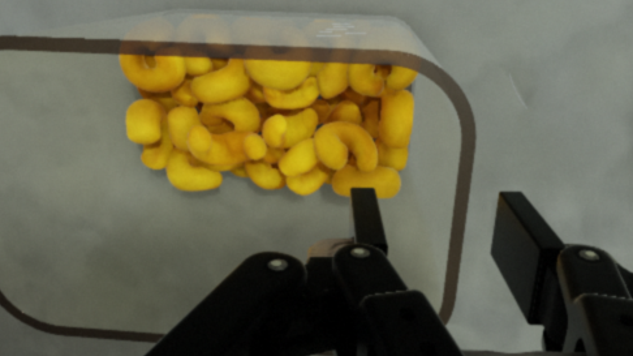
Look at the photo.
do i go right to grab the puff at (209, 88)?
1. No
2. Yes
1.
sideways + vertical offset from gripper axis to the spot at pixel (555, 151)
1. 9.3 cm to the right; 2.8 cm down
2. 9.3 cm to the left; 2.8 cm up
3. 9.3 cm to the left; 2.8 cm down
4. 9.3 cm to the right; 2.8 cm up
1.
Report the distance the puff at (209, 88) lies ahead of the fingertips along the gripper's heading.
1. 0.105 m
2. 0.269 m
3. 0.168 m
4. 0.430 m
1.
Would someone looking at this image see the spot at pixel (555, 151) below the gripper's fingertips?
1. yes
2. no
2.
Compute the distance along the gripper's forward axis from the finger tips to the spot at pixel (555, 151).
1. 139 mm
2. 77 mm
1.
